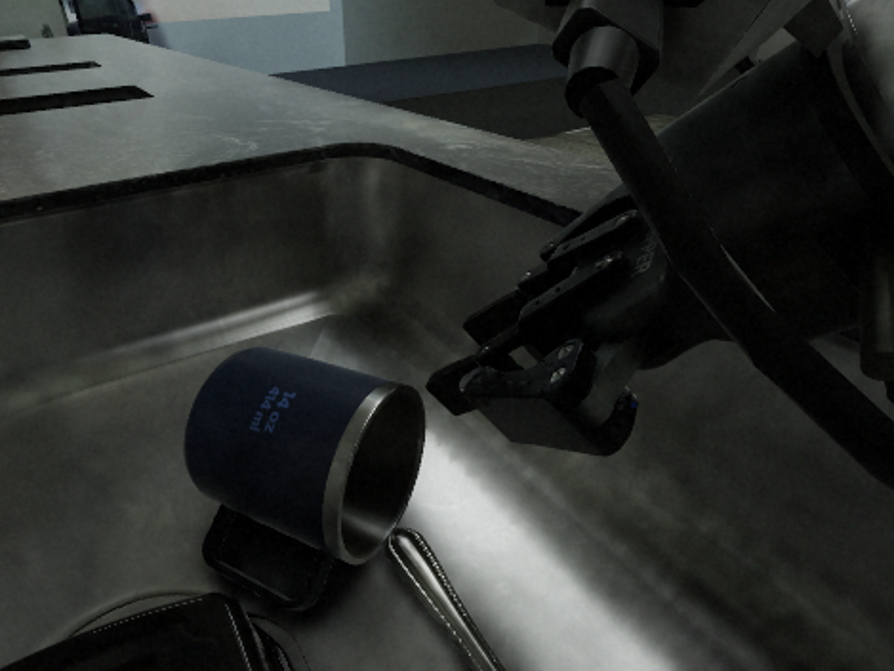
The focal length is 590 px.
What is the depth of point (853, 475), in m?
0.229
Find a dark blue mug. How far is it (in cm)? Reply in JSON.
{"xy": [256, 412], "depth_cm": 27.9}
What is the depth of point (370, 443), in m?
0.340
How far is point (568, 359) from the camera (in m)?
0.170
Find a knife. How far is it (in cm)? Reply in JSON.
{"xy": [420, 570], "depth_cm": 28.4}
